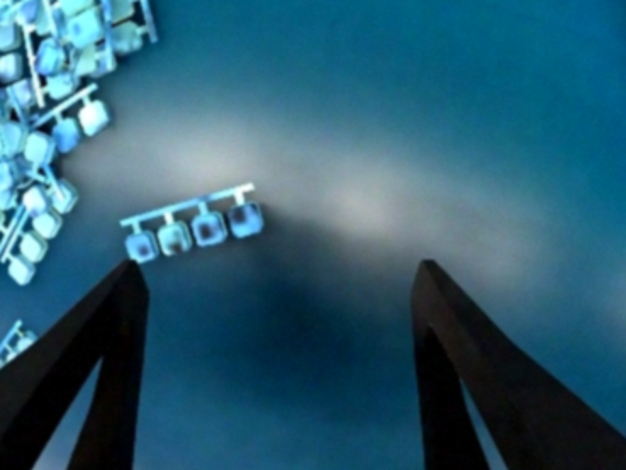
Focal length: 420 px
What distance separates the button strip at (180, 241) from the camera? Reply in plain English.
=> Estimated at 5.5 inches.
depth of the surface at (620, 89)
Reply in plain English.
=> Close to 5.2 inches.
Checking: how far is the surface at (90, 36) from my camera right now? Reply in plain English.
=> About 4.2 inches.
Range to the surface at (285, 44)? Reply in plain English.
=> Approximately 5.1 inches.
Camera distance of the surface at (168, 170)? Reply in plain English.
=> 5.5 inches from the camera.
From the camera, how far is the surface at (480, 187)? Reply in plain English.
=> 5.6 inches, roughly.
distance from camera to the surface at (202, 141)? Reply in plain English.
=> 5.4 inches, roughly.
